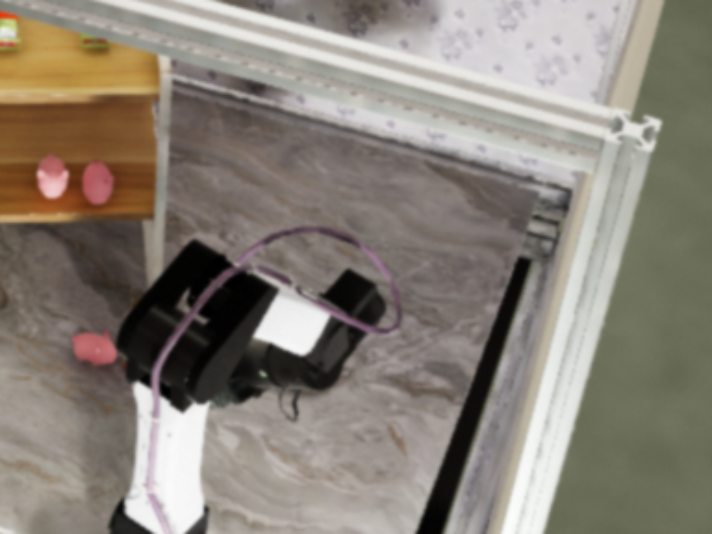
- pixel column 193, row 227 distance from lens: 8.8 feet
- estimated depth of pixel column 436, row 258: 8.9 feet
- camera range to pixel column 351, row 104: 4.7 feet
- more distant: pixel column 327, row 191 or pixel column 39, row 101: Pixel column 327, row 191
